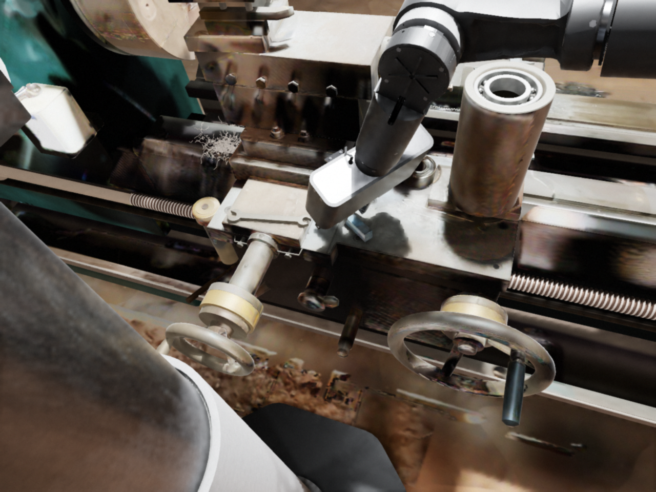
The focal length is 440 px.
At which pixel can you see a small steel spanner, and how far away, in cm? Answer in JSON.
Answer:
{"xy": [298, 220], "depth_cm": 60.5}

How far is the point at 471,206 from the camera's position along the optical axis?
22.82 inches

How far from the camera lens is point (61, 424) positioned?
0.202m

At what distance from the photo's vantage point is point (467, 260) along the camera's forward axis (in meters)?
0.569

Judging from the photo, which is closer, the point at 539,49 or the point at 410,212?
the point at 539,49

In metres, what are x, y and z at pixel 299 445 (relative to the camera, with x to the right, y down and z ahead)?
(-0.071, 0.498, 1.105)

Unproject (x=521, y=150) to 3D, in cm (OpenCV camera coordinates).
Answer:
(21.4, -10.5, 48.9)

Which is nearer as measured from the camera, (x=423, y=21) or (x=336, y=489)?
(x=423, y=21)

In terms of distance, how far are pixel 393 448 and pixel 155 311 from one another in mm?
838

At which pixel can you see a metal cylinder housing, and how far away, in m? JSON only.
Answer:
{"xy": [516, 131], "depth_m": 0.462}

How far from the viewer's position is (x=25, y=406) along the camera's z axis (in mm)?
181

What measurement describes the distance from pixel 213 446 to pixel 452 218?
41.7 cm

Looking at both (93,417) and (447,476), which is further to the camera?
(447,476)

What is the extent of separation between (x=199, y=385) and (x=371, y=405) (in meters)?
0.868

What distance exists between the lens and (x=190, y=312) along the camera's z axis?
1406 mm

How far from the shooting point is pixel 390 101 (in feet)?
1.206

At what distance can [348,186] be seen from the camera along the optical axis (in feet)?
1.504

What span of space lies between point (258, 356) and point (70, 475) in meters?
1.101

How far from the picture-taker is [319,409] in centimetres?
118.6
